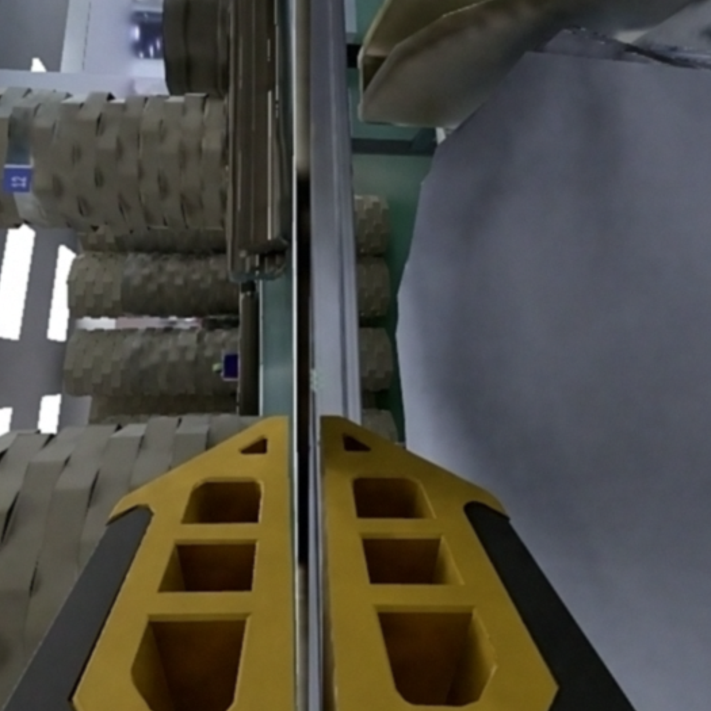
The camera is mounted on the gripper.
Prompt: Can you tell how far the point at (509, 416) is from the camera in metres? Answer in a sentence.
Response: The point at (509, 416) lies at roughly 0.29 metres from the camera.

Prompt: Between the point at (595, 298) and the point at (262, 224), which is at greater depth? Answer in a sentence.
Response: Between the point at (595, 298) and the point at (262, 224), the more distant from the lens is the point at (262, 224).

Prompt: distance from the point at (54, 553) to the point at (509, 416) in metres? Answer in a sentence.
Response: The distance of the point at (54, 553) from the point at (509, 416) is about 0.63 metres.

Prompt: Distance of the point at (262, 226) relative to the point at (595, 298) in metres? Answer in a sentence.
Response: The point at (595, 298) and the point at (262, 226) sit about 0.35 metres from each other.

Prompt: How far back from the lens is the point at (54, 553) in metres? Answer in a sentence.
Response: In camera coordinates, the point at (54, 553) has a depth of 0.66 metres.

